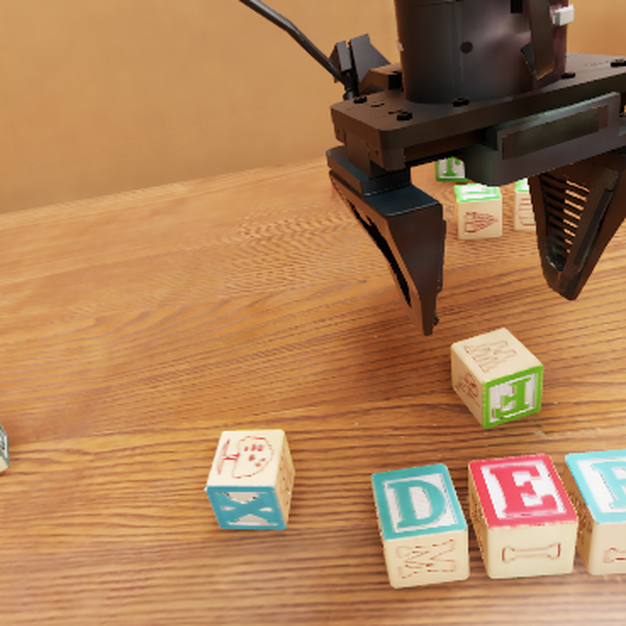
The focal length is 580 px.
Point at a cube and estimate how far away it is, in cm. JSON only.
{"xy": [494, 363], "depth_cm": 26.5}
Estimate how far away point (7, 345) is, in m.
0.423
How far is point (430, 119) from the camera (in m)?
0.186
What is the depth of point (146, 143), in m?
0.645
